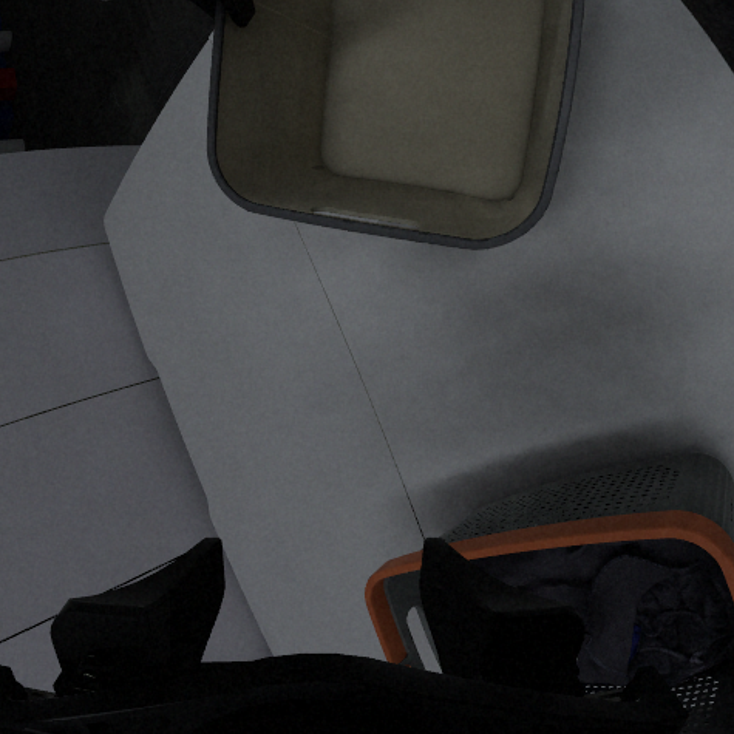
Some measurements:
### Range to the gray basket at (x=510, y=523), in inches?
17.3

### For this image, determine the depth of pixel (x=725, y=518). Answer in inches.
12.3

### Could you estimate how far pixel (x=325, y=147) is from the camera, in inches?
21.0

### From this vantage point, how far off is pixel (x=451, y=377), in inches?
23.8

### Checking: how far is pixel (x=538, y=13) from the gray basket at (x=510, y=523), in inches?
20.1

